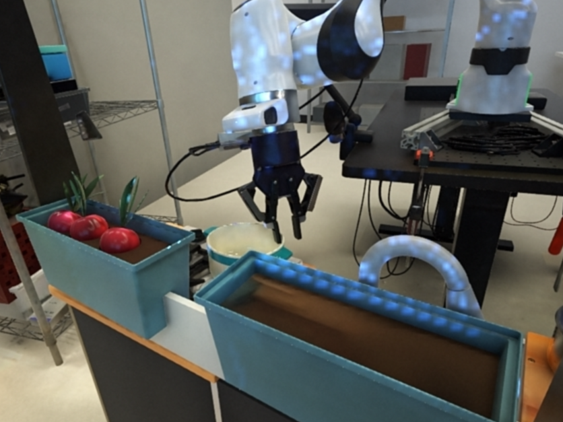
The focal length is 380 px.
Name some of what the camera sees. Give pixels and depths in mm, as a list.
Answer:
- blue planter (433, 414): 262 mm
- radish (128, 237): 478 mm
- tap spout (372, 265): 368 mm

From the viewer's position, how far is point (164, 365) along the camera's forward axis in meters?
0.541

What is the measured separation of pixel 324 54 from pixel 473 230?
558 mm

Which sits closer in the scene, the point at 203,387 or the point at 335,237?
the point at 203,387

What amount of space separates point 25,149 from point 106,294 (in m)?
0.255

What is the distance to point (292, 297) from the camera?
1.267 feet

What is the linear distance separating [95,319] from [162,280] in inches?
9.70

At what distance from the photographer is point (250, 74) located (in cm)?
53.1

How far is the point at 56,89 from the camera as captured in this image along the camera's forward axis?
117.9 cm

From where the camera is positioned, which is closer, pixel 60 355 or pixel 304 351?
pixel 304 351

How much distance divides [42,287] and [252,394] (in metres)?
1.187

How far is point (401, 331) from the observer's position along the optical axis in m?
0.339

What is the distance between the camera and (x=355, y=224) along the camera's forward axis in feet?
6.930

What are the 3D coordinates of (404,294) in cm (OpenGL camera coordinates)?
(49.2, -33.7, -154.1)

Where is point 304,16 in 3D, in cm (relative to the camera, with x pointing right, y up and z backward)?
(4.6, 41.3, -81.7)

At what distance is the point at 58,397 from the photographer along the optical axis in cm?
109.9

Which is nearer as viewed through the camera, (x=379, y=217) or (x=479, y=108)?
(x=479, y=108)

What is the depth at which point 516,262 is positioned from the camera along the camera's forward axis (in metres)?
1.741
